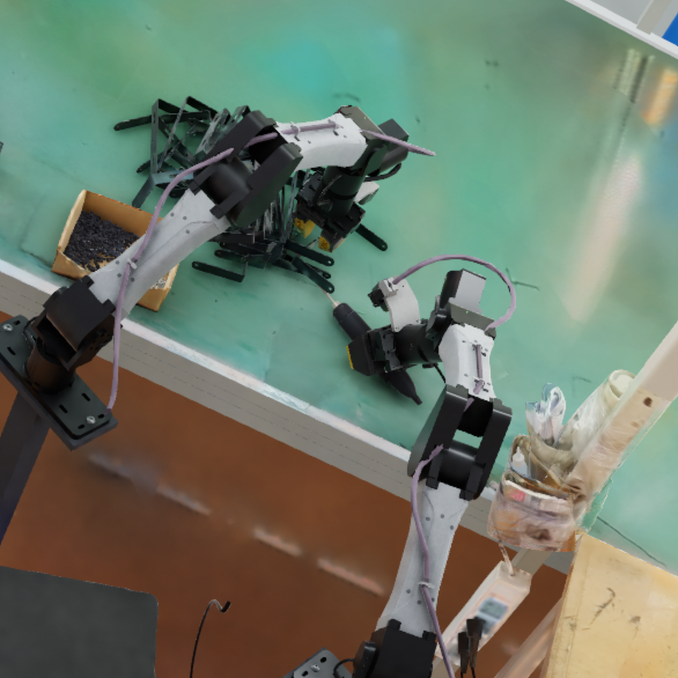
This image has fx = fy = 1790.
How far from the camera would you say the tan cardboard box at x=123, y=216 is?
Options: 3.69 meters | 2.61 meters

2.61 meters

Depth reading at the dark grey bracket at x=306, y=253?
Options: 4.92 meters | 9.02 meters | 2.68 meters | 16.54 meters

2.68 meters

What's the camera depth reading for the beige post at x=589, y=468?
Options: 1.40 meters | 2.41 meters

2.41 meters

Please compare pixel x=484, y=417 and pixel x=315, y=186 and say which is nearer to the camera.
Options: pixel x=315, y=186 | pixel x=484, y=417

pixel x=484, y=417

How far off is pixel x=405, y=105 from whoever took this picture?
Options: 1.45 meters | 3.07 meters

3.07 meters

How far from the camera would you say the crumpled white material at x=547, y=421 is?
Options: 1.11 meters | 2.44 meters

2.44 meters

